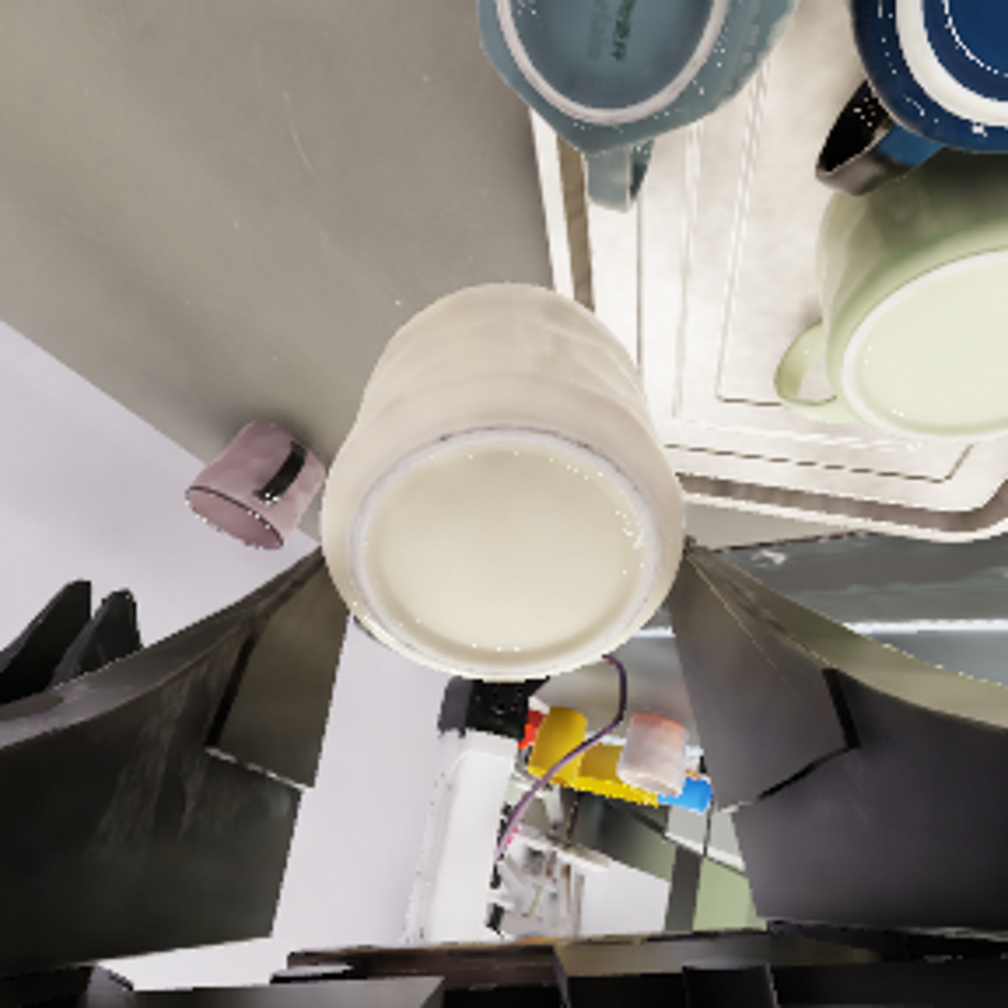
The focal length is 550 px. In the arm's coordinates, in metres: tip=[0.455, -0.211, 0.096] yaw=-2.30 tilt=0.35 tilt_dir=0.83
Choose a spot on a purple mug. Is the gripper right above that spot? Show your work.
Purple mug: pixel (260, 495)
Where the gripper would land: (653, 185)
Offset right in the picture ≈ -0.252 m
Offset up in the picture ≈ -0.244 m
Picture right, in the arm's axes = (cos(yaw), sin(yaw)) = (cos(-2.30), sin(-2.30)) = (-0.666, -0.746)
Picture up, in the arm's axes = (-sin(yaw), cos(yaw)) = (0.746, -0.666)
Move = offset right · picture right + offset up · picture up = -0.252 · (-0.666, -0.746) + (-0.244) · (0.746, -0.666) = (-0.014, 0.350) m
New position = tip + move = (0.455, -0.211) + (-0.014, 0.350) = (0.441, 0.139) m
Length of the move = √((-0.014)² + 0.350²) = 0.350 m
Lined up (within 0.02 m)? 0.350 ≥ 0.02, so no
